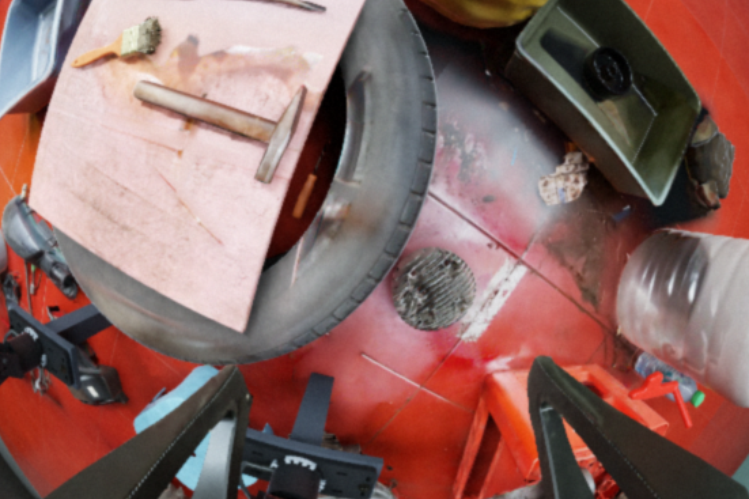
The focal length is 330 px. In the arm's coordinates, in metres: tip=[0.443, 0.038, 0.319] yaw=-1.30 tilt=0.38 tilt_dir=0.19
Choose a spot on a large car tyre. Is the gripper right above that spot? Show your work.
Large car tyre: pixel (283, 324)
Going straight down, the gripper lands at: (377, 250)
Gap right in the image ≈ -0.106 m
Gap up in the image ≈ -0.080 m
Image right, in the arm's axes = (cos(yaw), sin(yaw)) = (cos(-1.30), sin(-1.30)) = (0.267, -0.964)
Image up, in the arm's axes = (-sin(yaw), cos(yaw)) = (0.964, 0.267)
Move = gap right × image right + gap up × image up = -0.106 × (0.267, -0.964) + (-0.080) × (0.964, 0.267) = (-0.105, 0.081) m
Target = tip + move = (0.443, 0.038) + (-0.105, 0.081) = (0.338, 0.119) m
Length of the move = √((-0.105)² + 0.081²) = 0.133 m
Lined up (within 0.02 m)? 0.133 ≥ 0.02, so no
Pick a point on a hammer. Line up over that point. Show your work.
Hammer: pixel (181, 101)
Going straight down, the gripper lands at: (377, 250)
Gap right in the image ≈ -0.203 m
Gap up in the image ≈ 0.166 m
Image right, in the arm's axes = (cos(yaw), sin(yaw)) = (cos(-1.30), sin(-1.30)) = (0.267, -0.964)
Image up, in the arm's axes = (-sin(yaw), cos(yaw)) = (0.964, 0.267)
Move = gap right × image right + gap up × image up = -0.203 × (0.267, -0.964) + 0.166 × (0.964, 0.267) = (0.106, 0.240) m
Target = tip + move = (0.443, 0.038) + (0.106, 0.240) = (0.549, 0.278) m
Length of the move = √(0.106² + 0.240²) = 0.262 m
Lined up before moving (within 0.02 m)? 0.262 ≥ 0.02, so no
